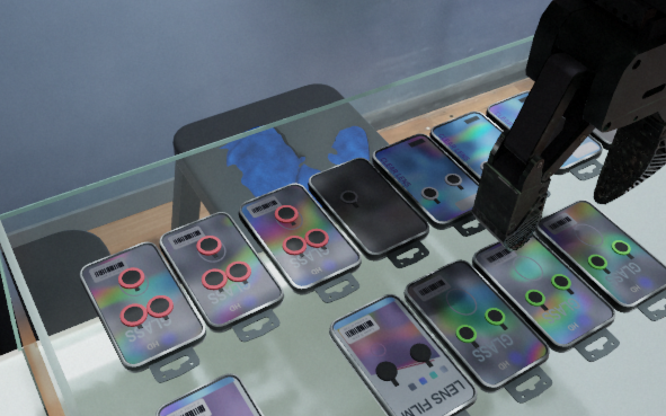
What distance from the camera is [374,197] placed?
57.5 cm

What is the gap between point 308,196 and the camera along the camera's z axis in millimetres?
573

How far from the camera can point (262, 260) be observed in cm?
52.5

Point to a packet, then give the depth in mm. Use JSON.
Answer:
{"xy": [473, 342], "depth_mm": 488}

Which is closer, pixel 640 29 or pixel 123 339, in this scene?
pixel 640 29

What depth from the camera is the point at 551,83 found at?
0.373m

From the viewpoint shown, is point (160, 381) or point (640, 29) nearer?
point (640, 29)

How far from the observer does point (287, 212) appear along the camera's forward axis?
558 millimetres

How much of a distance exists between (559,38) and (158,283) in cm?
29.6

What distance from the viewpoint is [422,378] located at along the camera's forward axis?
0.468 m

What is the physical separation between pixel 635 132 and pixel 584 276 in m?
0.118

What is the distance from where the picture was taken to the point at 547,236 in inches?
21.80

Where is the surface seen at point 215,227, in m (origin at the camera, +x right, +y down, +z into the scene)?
(-0.084, 0.014, 0.547)

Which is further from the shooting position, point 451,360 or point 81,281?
point 81,281

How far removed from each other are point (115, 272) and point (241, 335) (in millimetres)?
99

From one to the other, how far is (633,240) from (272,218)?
0.262 m

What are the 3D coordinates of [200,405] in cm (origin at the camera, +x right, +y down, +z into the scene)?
(-7.8, 11.5, 44.9)

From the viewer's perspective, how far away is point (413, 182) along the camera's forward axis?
589 millimetres
